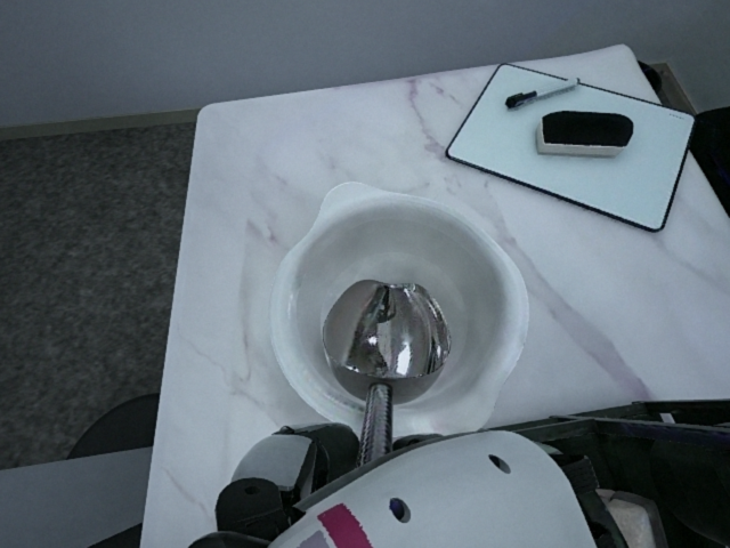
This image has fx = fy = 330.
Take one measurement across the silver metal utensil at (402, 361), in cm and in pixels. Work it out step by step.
Physical size ≈ 9.5 cm
Edges: (337, 380), (450, 348)
Size in the image = √((450 - 337)² + (380 - 348)²) = 117 px
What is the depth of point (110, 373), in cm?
111.7
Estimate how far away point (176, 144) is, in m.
1.502
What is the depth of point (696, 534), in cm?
28.6
